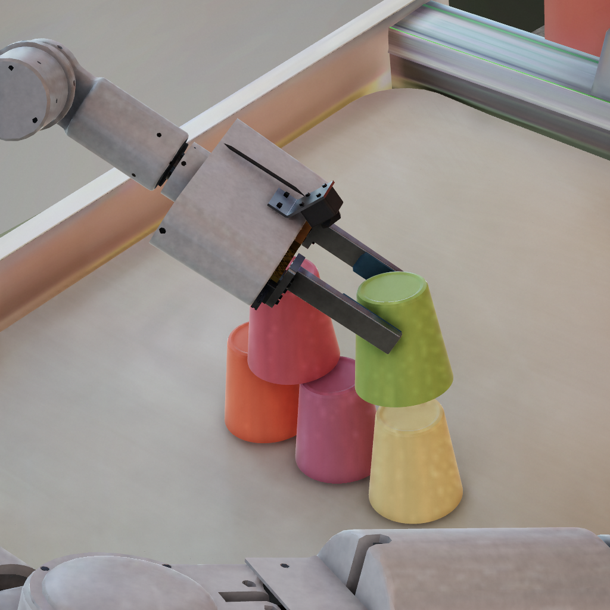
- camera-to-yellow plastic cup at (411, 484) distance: 1.71 m
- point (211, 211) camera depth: 1.57 m
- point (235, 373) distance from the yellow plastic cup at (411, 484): 0.19 m
